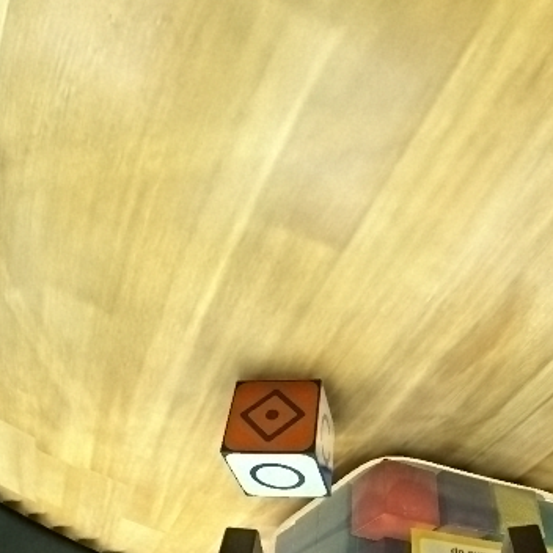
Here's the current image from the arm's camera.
Input: Which lies at a shorter distance from the camera: the surface at (508, 93) or the cube at (292, 431)?
Output: surface at (508, 93)
Input: Depth check: which is nearer the camera, the surface at (66, 198) or the surface at (426, 150)?
Output: surface at (426, 150)
Input: How far is the surface at (374, 285) from where the picture was taken? [millimetres] Just the number.
Output: 144
Input: Would you say the surface at (36, 508) lies more than 700 millimetres from where the camera is?
Output: Nope
Input: At what distance from the camera does the surface at (66, 421) appear? [millimetres] Just the number.
Output: 222
Input: what is distance of the surface at (266, 22) to the camera
[millimetres] Just the number.
Output: 104
Input: how far is it the cube at (292, 431) to the surface at (508, 93)
[millimetres] Just the number.
Output: 113
